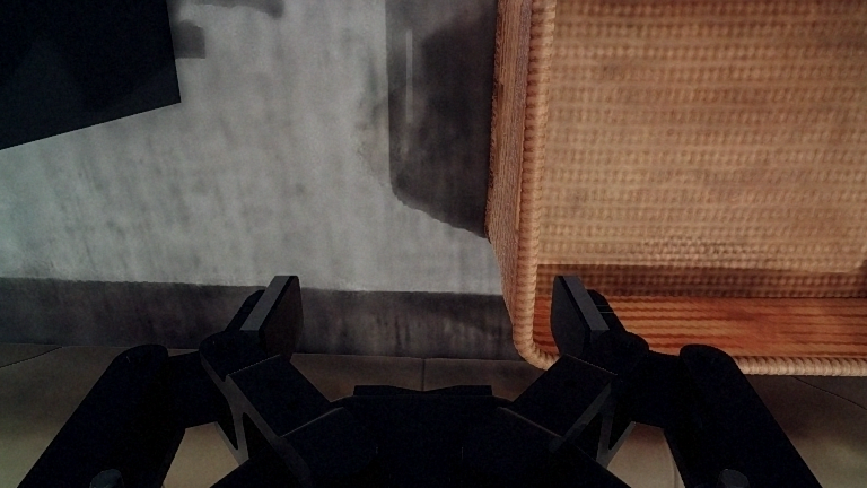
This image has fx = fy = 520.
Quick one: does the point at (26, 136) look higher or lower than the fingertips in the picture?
higher
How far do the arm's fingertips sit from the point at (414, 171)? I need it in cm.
42 centimetres
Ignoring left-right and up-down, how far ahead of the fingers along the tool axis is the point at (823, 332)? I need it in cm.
22 centimetres
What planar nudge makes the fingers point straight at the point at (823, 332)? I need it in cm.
33 centimetres right and 15 centimetres down
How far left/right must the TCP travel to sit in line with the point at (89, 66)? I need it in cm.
27 centimetres left
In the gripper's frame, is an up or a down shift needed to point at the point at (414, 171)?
down
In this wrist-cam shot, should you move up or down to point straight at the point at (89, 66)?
up
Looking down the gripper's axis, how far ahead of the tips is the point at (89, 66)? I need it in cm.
27 centimetres
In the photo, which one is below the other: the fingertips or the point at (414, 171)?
the fingertips
